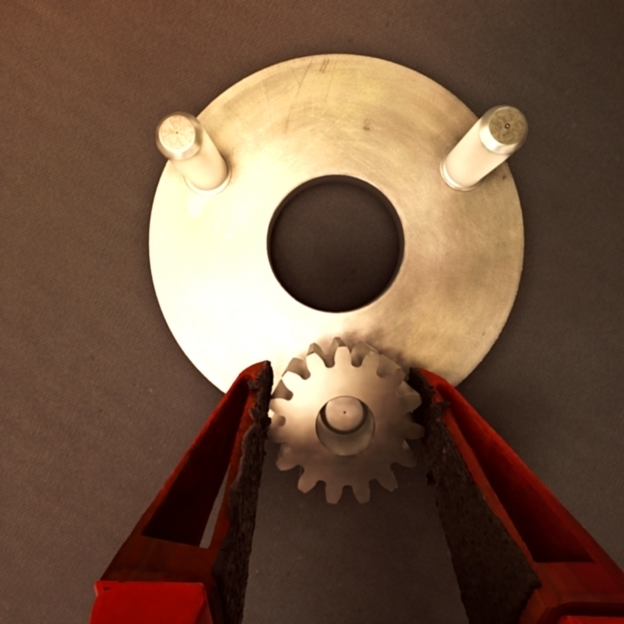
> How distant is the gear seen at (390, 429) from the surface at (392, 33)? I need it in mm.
Roughly 145 millimetres.
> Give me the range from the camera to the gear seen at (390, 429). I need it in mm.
83 millimetres or so.
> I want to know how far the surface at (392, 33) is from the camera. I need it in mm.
123 millimetres from the camera.
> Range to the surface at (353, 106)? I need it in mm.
Approximately 115 millimetres.
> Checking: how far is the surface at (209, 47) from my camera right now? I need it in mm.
123 millimetres from the camera.
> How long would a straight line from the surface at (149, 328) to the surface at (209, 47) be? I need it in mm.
They're about 112 millimetres apart.
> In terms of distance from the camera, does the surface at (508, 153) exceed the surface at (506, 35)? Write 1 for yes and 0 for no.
0
